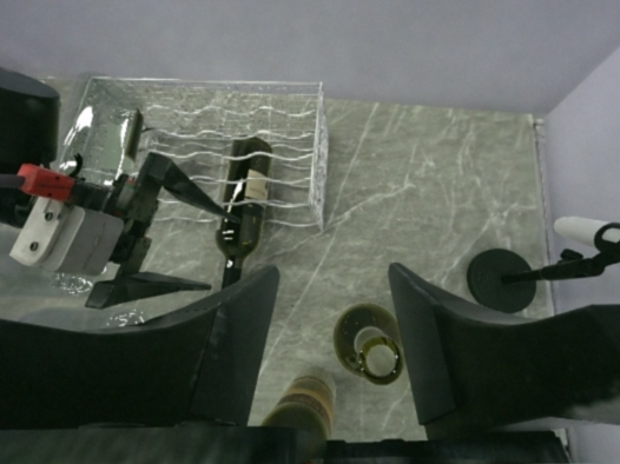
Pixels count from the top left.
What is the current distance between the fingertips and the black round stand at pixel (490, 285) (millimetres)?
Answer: 405 millimeters
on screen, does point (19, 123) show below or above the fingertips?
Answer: above
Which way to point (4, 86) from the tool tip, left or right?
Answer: left
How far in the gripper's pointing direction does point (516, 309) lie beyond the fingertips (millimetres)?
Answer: 100 millimeters
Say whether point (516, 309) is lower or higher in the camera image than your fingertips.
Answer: lower
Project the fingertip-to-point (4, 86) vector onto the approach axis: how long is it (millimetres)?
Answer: 114 millimeters
